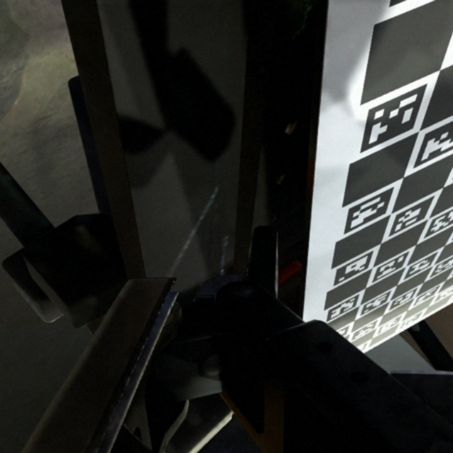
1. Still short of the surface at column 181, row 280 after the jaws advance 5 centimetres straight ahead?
no
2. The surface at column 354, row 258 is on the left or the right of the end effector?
left
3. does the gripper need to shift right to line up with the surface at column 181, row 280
no
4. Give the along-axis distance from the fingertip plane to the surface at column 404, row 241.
2.3 centimetres
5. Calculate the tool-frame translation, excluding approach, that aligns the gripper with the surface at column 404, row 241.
0.7 centimetres right, 1.0 centimetres down
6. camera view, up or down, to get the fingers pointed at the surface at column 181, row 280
down
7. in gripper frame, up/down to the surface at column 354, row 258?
1.0 centimetres down
